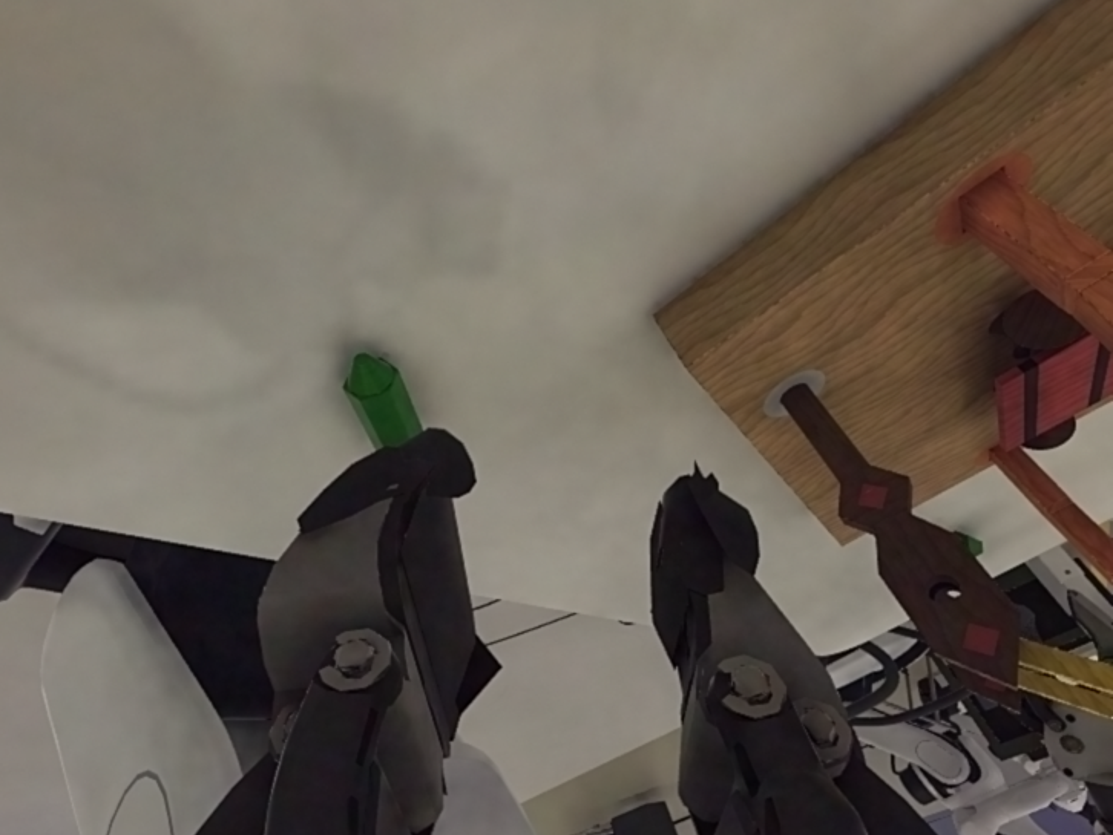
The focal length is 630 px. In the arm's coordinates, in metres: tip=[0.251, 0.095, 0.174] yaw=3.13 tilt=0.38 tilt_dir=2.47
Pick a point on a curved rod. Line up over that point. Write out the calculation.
Curved rod: at (1049, 688)
Spot straight below the gripper: (462, 257)
Error right in the picture ≈ 0.179 m
Error up in the picture ≈ -0.149 m
Picture right, in the arm's axes = (cos(yaw), sin(yaw)) = (cos(3.13), sin(3.13)) = (-1.000, 0.012)
Picture up, in the arm's axes = (-sin(yaw), cos(yaw)) = (-0.012, -1.000)
Move = error right × picture right + error up × picture up = 0.179 × (-1.000, 0.012) + (-0.149) × (-0.012, -1.000) = (-0.177, 0.151) m
Goal = tip + move = (0.251, 0.095) + (-0.177, 0.151) = (0.074, 0.246) m
Distance to move = √((-0.177)² + 0.151²) = 0.233 m
Lined up before the move (within 0.02 m)? 0.233 ≥ 0.02, so no
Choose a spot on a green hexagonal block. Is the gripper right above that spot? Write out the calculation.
Green hexagonal block: at (377, 414)
Spot straight below the gripper: (462, 257)
Error right in the picture ≈ -0.037 m
Error up in the picture ≈ -0.036 m
Picture right, in the arm's axes = (cos(yaw), sin(yaw)) = (cos(3.13), sin(3.13)) = (-1.000, 0.012)
Picture up, in the arm's axes = (-sin(yaw), cos(yaw)) = (-0.012, -1.000)
Move = error right × picture right + error up × picture up = -0.037 × (-1.000, 0.012) + (-0.036) × (-0.012, -1.000) = (0.037, 0.036) m
Goal = tip + move = (0.251, 0.095) + (0.037, 0.036) = (0.288, 0.131) m
Distance to move = √(0.037² + 0.036²) = 0.052 m
Lined up (within 0.02 m)? 0.052 ≥ 0.02, so no
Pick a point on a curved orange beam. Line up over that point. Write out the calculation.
Curved orange beam: at (1038, 238)
Spot straight below the gripper: (462, 257)
Error right in the picture ≈ 0.143 m
Error up in the picture ≈ 0.003 m
Picture right, in the arm's axes = (cos(yaw), sin(yaw)) = (cos(3.13), sin(3.13)) = (-1.000, 0.012)
Picture up, in the arm's axes = (-sin(yaw), cos(yaw)) = (-0.012, -1.000)
Move = error right × picture right + error up × picture up = 0.143 × (-1.000, 0.012) + 0.003 × (-0.012, -1.000) = (-0.143, -0.001) m
Goal = tip + move = (0.251, 0.095) + (-0.143, -0.001) = (0.108, 0.094) m
Distance to move = √((-0.143)² + (-0.001)²) = 0.143 m
Lined up before the move (within 0.02 m)? 0.143 ≥ 0.02, so no
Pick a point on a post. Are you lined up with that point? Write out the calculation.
Post: at (971, 636)
Spot straight below the gripper: (462, 257)
Error right in the picture ≈ 0.106 m
Error up in the picture ≈ -0.066 m
Picture right, in the arm's axes = (cos(yaw), sin(yaw)) = (cos(3.13), sin(3.13)) = (-1.000, 0.012)
Picture up, in the arm's axes = (-sin(yaw), cos(yaw)) = (-0.012, -1.000)
Move = error right × picture right + error up × picture up = 0.106 × (-1.000, 0.012) + (-0.066) × (-0.012, -1.000) = (-0.105, 0.067) m
Goal = tip + move = (0.251, 0.095) + (-0.105, 0.067) = (0.146, 0.162) m
Distance to move = √((-0.105)² + 0.067²) = 0.125 m
Lined up (within 0.02 m)? 0.125 ≥ 0.02, so no
